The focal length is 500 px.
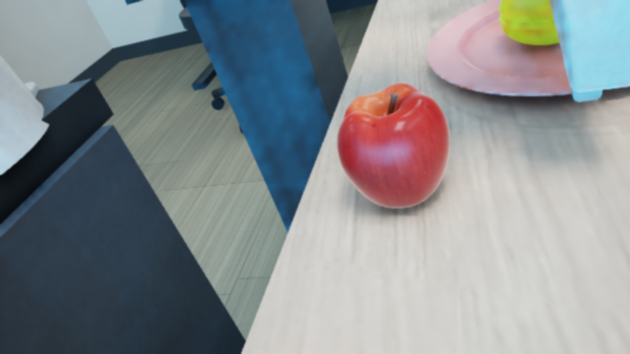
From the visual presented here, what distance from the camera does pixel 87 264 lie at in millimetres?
284

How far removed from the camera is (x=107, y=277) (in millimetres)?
298

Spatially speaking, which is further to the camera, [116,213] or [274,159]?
[274,159]

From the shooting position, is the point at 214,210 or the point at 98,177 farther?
the point at 214,210

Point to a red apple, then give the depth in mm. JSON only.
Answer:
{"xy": [414, 130], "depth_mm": 301}

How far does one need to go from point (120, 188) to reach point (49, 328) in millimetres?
92

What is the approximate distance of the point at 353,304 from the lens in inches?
11.52

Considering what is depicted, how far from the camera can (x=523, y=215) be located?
0.309 m

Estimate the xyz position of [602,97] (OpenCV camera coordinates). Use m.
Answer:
(0.220, -0.060, 0.381)

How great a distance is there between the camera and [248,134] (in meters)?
0.757

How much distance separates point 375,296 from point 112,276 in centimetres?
15.8

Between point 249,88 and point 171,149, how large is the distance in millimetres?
1528

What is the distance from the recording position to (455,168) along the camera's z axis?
1.199 feet

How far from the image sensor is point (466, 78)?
439 millimetres

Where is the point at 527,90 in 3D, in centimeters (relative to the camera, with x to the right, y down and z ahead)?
(16.7, -6.8, 39.3)

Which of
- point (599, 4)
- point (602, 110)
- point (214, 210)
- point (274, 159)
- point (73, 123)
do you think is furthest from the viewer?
point (214, 210)

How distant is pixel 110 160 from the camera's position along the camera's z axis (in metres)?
0.309

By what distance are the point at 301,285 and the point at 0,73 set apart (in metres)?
0.210
